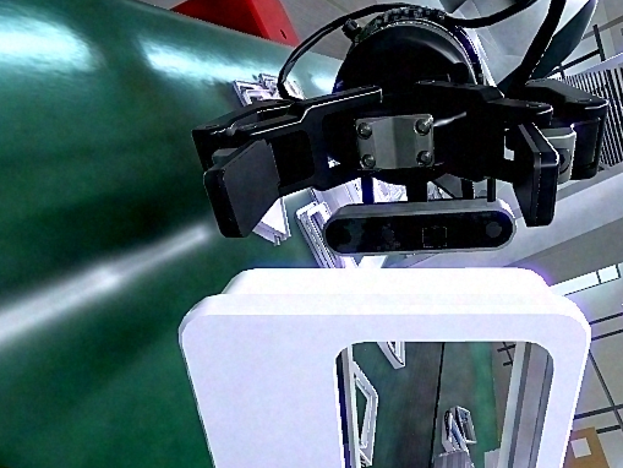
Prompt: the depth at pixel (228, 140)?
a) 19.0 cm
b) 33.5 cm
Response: a

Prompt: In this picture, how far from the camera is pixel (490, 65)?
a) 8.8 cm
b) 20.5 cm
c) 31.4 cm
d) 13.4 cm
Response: c

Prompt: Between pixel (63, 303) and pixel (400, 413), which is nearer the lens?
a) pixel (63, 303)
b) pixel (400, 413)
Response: a

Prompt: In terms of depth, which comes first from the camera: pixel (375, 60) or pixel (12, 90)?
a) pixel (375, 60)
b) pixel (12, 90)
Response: a

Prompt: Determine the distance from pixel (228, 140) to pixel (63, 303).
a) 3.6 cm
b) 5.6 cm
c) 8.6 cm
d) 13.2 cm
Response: d

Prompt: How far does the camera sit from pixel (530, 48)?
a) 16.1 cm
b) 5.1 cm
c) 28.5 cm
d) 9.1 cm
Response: a

